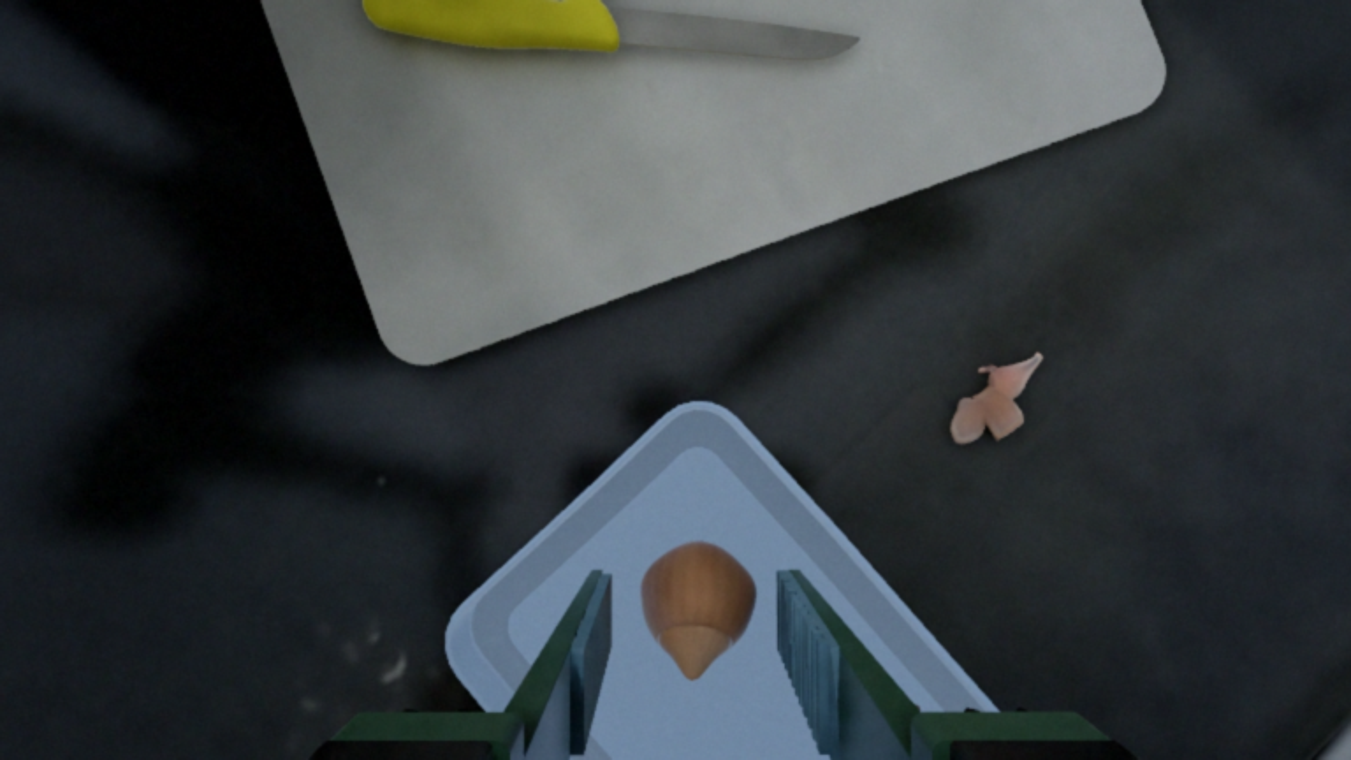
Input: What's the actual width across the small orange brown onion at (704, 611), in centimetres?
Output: 3.4 centimetres
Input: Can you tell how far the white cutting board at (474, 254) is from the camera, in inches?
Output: 7.1 inches
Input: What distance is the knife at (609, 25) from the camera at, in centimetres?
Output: 17.4 centimetres
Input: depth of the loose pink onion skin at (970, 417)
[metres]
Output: 0.179 metres
